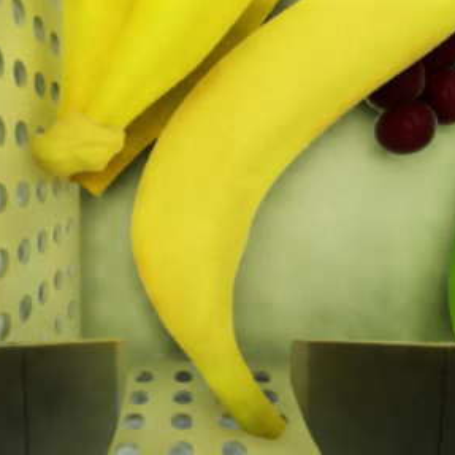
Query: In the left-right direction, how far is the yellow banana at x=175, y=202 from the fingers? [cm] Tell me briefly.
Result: 0.8 centimeters left, approximately.
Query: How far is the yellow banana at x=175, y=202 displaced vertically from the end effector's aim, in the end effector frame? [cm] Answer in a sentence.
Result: Shift 3.4 centimeters up to line up.
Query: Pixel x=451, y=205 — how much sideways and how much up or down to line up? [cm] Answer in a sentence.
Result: Shift it 9.4 centimeters right and 3.1 centimeters up.
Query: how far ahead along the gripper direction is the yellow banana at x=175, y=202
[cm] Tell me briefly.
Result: 2.6 centimeters from the fingertips.
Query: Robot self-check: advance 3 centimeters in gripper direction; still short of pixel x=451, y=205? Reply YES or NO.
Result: YES.
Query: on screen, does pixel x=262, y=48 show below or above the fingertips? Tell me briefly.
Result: Pixel x=262, y=48 appears above the fingertips in the photo.
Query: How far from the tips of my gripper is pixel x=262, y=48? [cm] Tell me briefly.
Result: Something like 8.5 centimeters.
